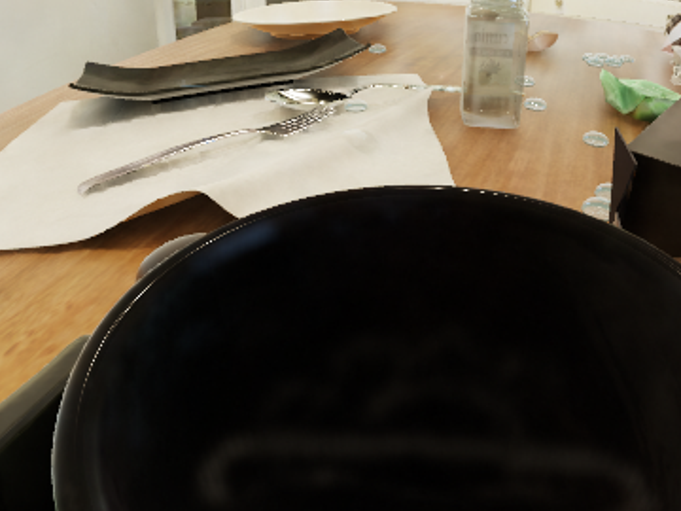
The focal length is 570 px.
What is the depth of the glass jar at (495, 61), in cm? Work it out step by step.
Real size ≈ 4.2 cm
Edge pixels: (463, 59), (525, 64)
Size in pixels = √((525 - 463)² + (64 - 59)²) = 62 px
Depth = focal length × real size / size in pixels = 570 × 4.2 / 62 = 38.6 cm
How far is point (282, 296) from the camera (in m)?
0.090
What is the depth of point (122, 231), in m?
0.270
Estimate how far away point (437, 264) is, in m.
0.095
